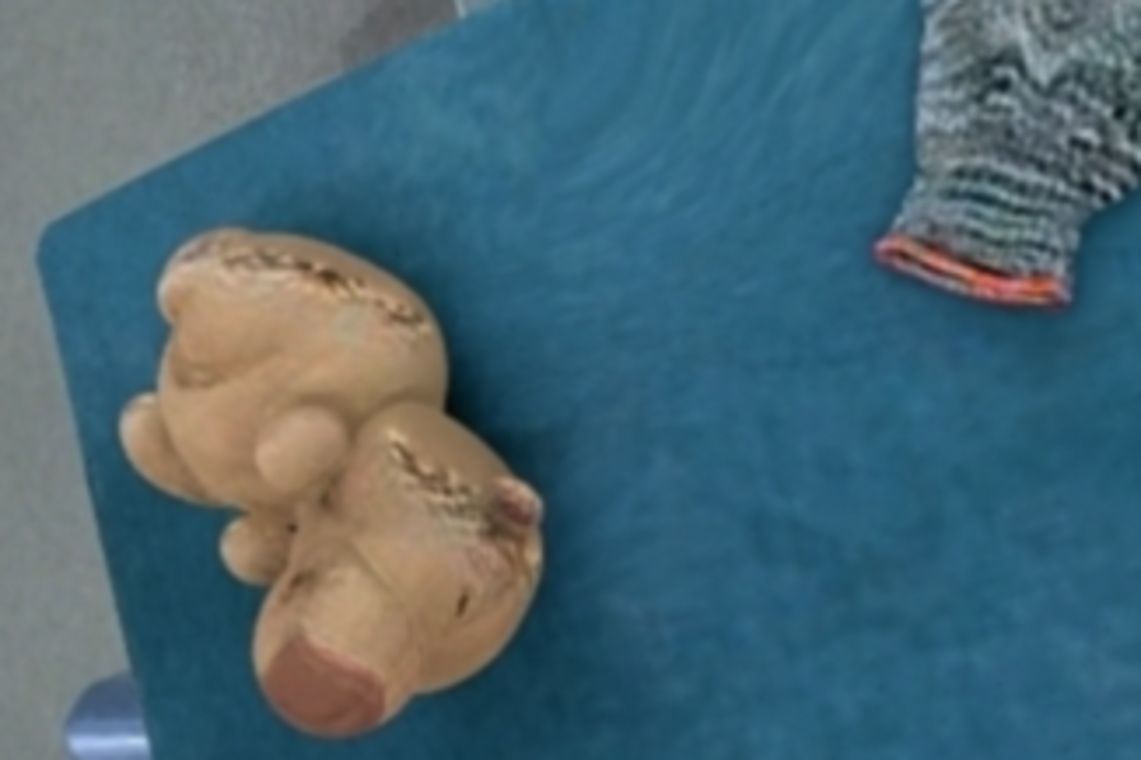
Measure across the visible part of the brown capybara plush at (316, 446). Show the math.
Physical size ~ 22.4 cm
Edge pixels: (196, 237), (451, 682)
Size in the image = sqrt((451 - 196)**2 + (682 - 237)**2) = 513 px
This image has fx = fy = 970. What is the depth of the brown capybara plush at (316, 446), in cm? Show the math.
Depth = focal length * physical size / size in the image = 970 * 22.4 / 513 = 42.4 cm
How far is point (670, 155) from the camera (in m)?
0.444
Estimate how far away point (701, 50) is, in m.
0.435
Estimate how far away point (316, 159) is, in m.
0.527
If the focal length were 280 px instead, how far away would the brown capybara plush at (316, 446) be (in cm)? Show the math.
Depth = focal length * physical size / size in the image = 280 * 22.4 / 513 = 12.2 cm
